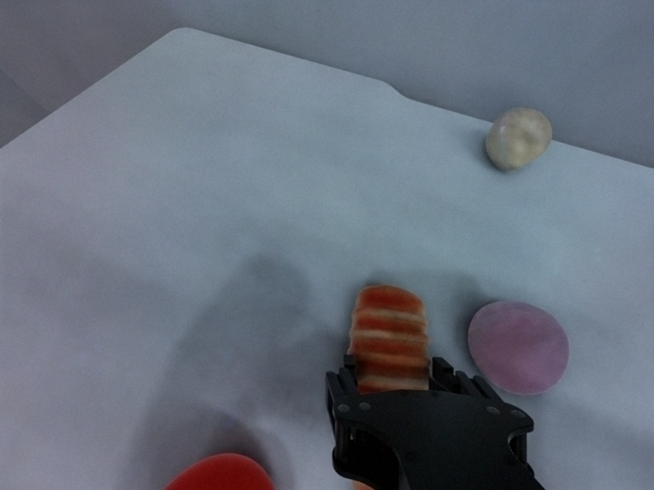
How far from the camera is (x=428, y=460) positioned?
0.285 ft

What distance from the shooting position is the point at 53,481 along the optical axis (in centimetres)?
17.7

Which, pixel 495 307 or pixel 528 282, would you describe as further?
pixel 528 282

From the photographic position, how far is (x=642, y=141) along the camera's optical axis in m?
0.309

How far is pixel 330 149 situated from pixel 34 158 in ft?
1.221

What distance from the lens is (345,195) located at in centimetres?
28.8

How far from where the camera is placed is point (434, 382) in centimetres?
15.0

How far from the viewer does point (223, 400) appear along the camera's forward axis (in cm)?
19.8

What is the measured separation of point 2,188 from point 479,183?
0.563 m

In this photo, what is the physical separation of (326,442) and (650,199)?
0.436m

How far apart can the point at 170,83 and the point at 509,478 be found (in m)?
0.532

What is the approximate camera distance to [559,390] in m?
0.202

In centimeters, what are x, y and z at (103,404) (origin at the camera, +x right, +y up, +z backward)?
(-17.8, -12.7, -19.7)

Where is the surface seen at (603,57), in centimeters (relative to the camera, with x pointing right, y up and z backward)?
(29.7, 20.1, -26.6)

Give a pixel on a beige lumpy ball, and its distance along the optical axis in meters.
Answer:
(531, 133), 0.264 meters

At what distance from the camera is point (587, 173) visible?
0.993 feet

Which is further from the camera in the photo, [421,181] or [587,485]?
[421,181]

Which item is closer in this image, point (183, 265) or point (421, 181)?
point (183, 265)
